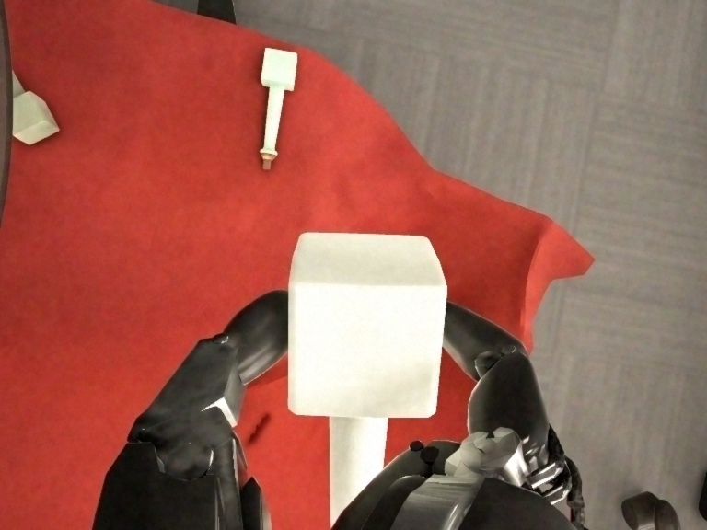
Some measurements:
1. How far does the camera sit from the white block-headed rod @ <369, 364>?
about 15.4 centimeters
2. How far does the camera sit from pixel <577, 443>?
about 109.5 centimeters
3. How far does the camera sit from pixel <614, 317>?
about 110.1 centimeters
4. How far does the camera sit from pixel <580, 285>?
about 109.3 centimeters
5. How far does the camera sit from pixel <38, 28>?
about 73.7 centimeters
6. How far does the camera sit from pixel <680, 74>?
about 111.2 centimeters
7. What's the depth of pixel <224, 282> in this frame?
about 76.7 centimeters
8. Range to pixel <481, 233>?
about 91.1 centimeters
